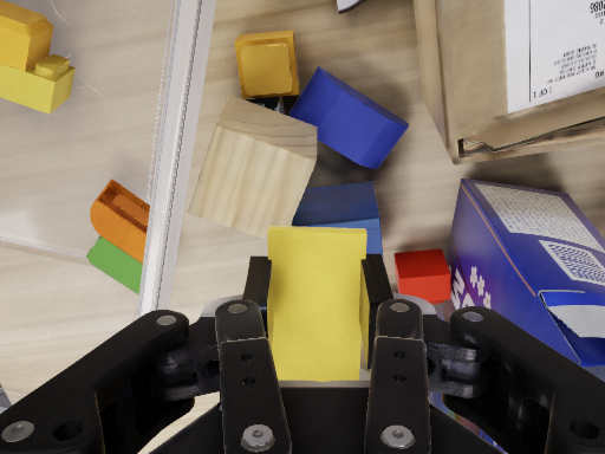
What forward advance puts the fingertips level with the dark blue toy block at [360, 117]?
6.1 inches
State the gripper-frame displacement from the fingertips to the amber block at [254, 53].
left 1.2 inches, up 2.5 inches, forward 5.9 inches
How far to the left or right of where the gripper is pointing is the red block at [411, 267]?
right 2.6 inches
Vertical offset of the wooden block at [267, 170] w.r.t. gripper axis, end-effector frame.
up 0.5 inches
How far laterally do the gripper fingers have to travel to be aligned with the dark blue toy block at [360, 117]?
right 1.1 inches
